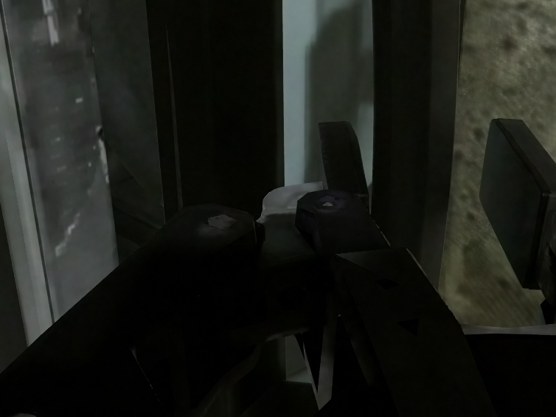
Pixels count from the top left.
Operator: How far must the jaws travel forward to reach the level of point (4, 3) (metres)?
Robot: 0.031 m
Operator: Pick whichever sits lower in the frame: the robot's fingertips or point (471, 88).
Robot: The robot's fingertips
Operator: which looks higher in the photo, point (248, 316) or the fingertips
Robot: The fingertips
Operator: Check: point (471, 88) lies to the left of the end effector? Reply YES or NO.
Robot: NO
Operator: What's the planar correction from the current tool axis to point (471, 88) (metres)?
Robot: 0.058 m to the right, 0.043 m down
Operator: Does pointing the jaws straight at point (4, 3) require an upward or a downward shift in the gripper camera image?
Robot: Up
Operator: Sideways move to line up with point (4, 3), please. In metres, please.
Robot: 0.100 m to the left
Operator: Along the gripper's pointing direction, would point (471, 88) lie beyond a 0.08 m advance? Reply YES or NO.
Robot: YES
